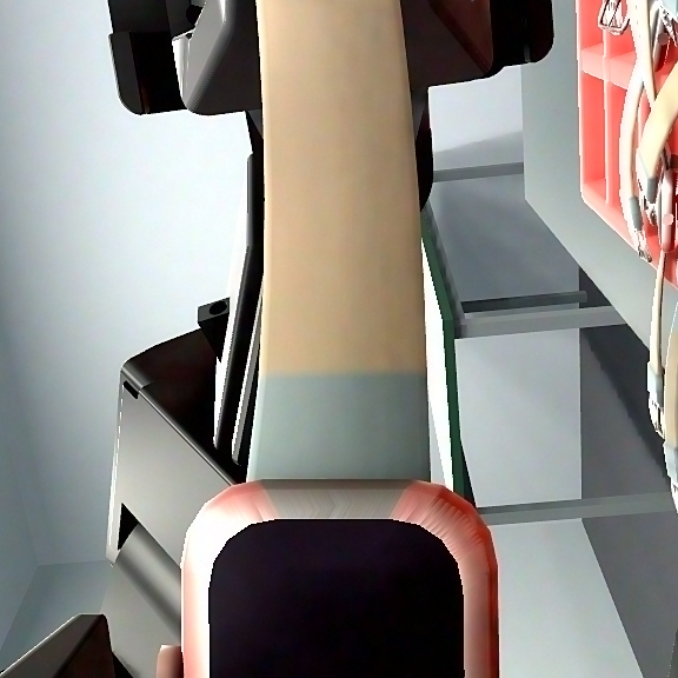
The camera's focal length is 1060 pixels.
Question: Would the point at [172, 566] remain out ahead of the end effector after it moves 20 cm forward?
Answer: Yes

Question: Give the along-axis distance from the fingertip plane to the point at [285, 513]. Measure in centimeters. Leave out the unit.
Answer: 1.2

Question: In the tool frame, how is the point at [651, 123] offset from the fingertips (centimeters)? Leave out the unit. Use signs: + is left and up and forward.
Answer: [-12.0, -4.6, 38.4]

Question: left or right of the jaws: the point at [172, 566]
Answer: left

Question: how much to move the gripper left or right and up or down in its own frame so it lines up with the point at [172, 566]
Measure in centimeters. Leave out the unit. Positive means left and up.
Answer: [9.1, -23.8]

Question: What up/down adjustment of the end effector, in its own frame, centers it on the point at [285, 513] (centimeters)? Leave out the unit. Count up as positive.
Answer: 1.0

